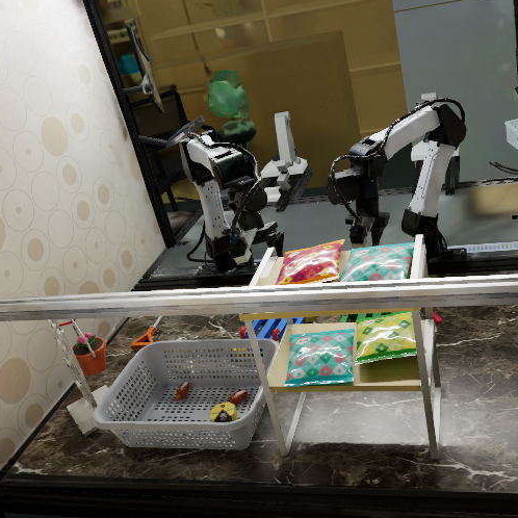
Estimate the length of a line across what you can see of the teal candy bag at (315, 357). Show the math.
Real size ≈ 11.8 cm
Edge pixels: (289, 360), (352, 355)
Size in pixels = √((352 − 289)² + (360 − 355)²) = 63 px
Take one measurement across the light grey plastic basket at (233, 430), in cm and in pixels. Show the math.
Real size ≈ 24.9 cm
Edge pixels: (179, 340), (179, 448)
Size in pixels = 448 − 340 = 108 px
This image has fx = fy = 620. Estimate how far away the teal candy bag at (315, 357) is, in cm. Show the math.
Depth = focal length × real size ÷ size in pixels = 620 × 11.8 ÷ 63 = 116.1 cm
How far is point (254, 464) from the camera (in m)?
1.20
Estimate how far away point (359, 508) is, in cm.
108.1
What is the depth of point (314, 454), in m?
1.19
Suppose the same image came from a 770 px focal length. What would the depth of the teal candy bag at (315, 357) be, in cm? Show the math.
Depth = focal length × real size ÷ size in pixels = 770 × 11.8 ÷ 63 = 144.2 cm
